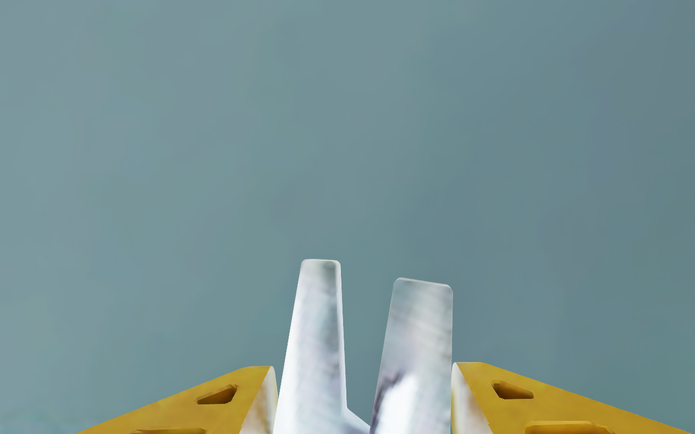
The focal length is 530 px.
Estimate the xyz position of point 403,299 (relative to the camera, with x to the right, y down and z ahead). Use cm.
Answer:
(0.9, 1.4, 8.8)

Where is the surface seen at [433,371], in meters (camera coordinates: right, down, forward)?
(0.014, 0.026, 0.087)

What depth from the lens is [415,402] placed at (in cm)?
8.7

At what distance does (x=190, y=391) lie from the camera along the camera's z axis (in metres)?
0.082

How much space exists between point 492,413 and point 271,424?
0.128 ft

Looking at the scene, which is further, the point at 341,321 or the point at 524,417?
the point at 341,321

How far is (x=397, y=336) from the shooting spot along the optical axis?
0.289 feet

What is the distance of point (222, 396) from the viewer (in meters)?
0.083

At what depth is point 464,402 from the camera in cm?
8.4

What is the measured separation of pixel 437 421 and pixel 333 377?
0.060ft

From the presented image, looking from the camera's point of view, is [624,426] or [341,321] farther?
[341,321]

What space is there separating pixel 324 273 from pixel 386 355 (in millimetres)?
17

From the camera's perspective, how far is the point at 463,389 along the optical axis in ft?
0.276

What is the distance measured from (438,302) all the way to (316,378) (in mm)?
24

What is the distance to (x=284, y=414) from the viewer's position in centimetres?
8.9

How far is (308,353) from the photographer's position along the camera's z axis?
89 mm
